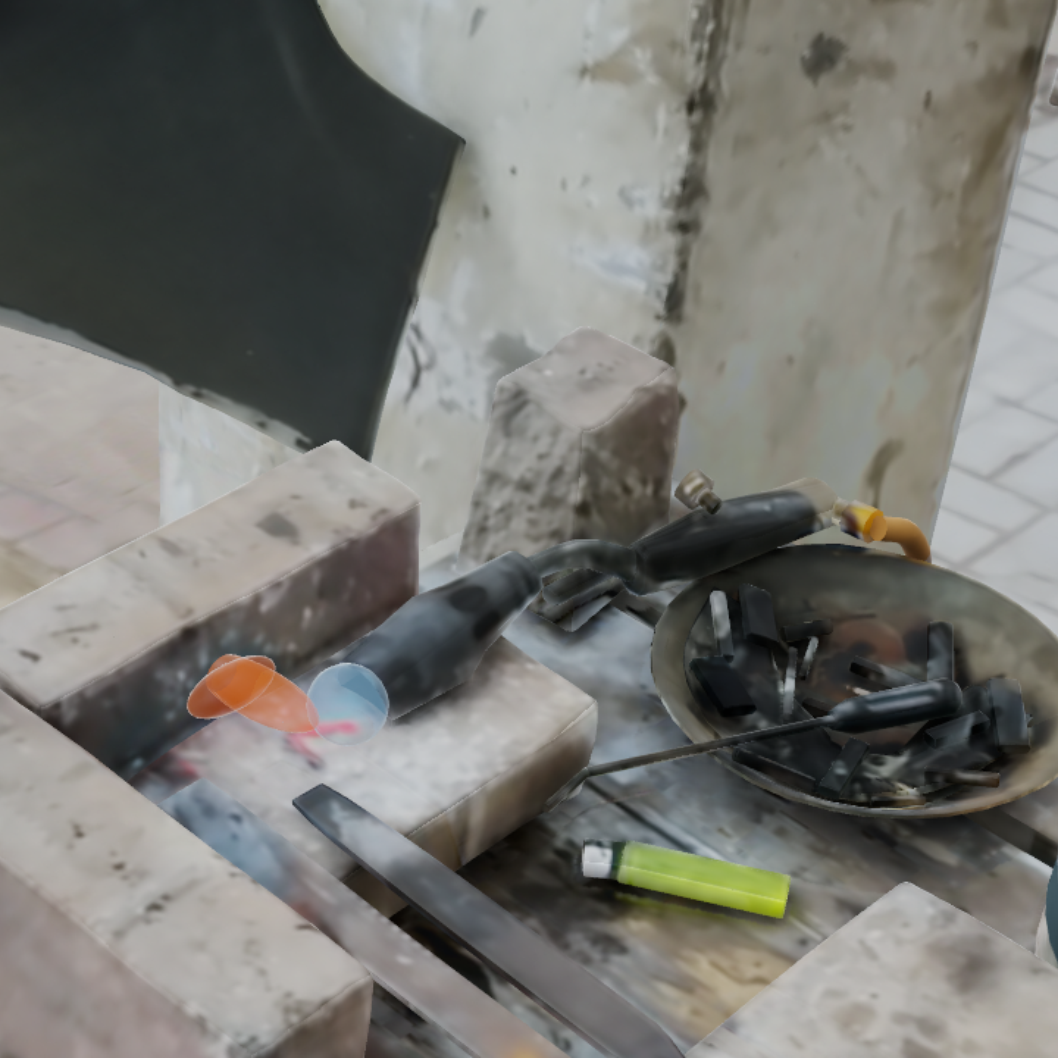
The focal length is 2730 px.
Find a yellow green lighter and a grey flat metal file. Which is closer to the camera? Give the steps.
Yellow green lighter: pixel (735, 891), depth ≈ 105.5 cm
Grey flat metal file: pixel (494, 944), depth ≈ 94.8 cm
Comparison: 94.8 < 105.5
Closer: grey flat metal file
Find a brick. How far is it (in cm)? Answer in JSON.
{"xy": [41, 864], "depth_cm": 91.3}
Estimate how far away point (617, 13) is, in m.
1.210
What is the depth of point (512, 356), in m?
1.342
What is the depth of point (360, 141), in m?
1.285
